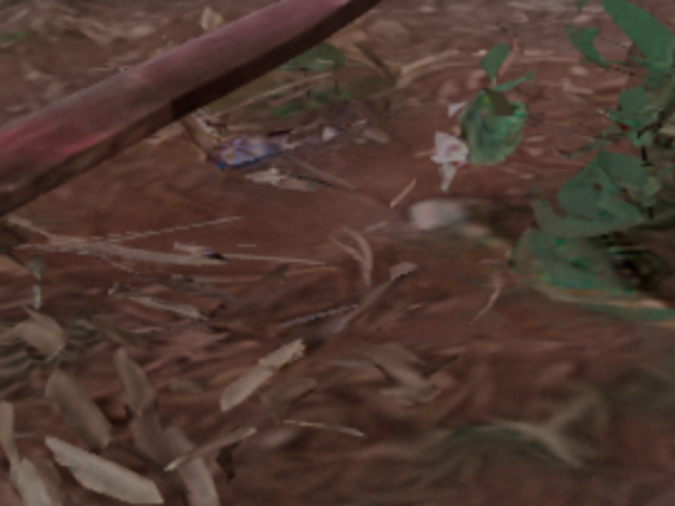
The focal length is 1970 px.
Q: Which of these two is further from the camera: the surface at (222, 477), the surface at (112, 190)?
A: the surface at (112, 190)
Q: So how far away from us is the surface at (172, 356) in this picture?
A: 55 cm
Q: Does the surface at (270, 404) lie beyond 30 cm of the camera? (yes/no)
A: yes
Q: I'm trying to figure out if the surface at (293, 499) or the surface at (137, 101) is closer to the camera. Which?
A: the surface at (293, 499)
Q: Give me the range from the camera to the surface at (424, 89).
A: 75 cm
Q: need distance the surface at (424, 89) to the surface at (172, 356)
A: 23 cm
